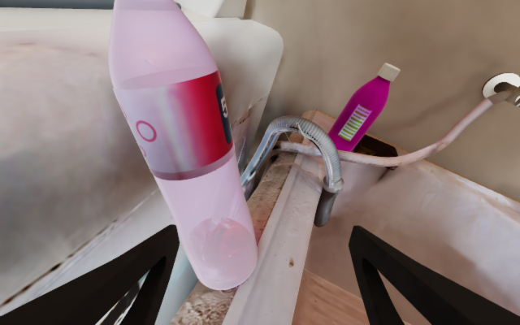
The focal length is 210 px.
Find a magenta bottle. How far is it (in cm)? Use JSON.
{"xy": [366, 112], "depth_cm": 39.3}
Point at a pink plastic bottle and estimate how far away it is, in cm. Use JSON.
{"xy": [201, 157], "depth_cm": 12.8}
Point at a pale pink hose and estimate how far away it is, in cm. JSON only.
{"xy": [377, 162], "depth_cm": 38.6}
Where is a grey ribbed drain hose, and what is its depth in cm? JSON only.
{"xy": [290, 125], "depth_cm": 30.5}
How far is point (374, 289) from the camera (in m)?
0.089
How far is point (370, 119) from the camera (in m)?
0.403
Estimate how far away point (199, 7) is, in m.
0.341
